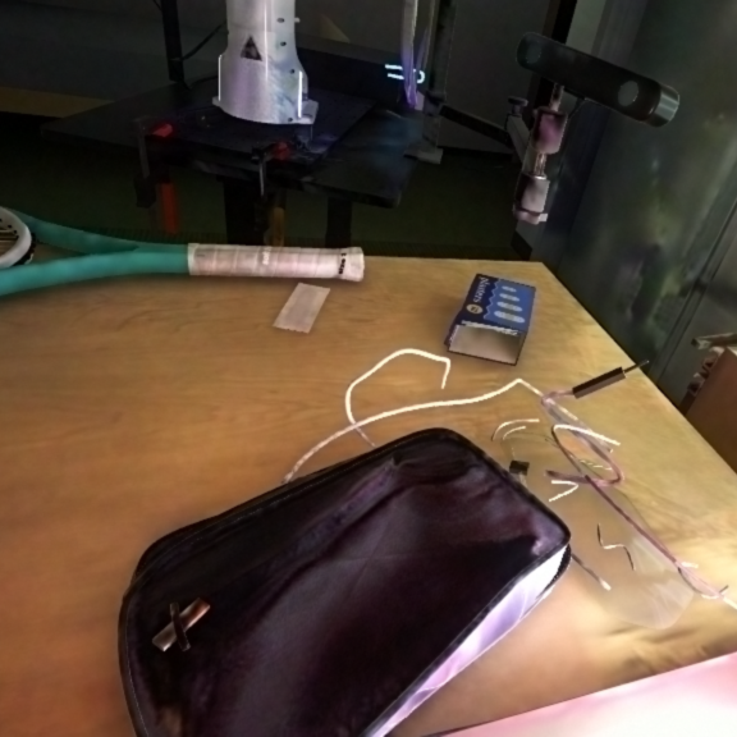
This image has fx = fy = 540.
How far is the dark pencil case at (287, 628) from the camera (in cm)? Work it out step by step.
True size: about 23.8 cm
Opposite edges: (125, 699), (556, 513)
Size in the image = sqrt((556 - 125)^2 + (699 - 513)^2) = 469 px
Depth = focal length * true size / size in the image = 540 * 23.8 / 469 = 27.4 cm
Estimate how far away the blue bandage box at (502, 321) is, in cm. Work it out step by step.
True size: about 7.1 cm
Opposite edges: (459, 311), (528, 328)
Size in the image = sqrt((528 - 459)^2 + (328 - 311)^2) = 71 px
Depth = focal length * true size / size in the image = 540 * 7.1 / 71 = 54.0 cm
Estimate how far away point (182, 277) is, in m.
0.577
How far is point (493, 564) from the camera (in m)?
0.303
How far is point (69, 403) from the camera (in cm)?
40.6
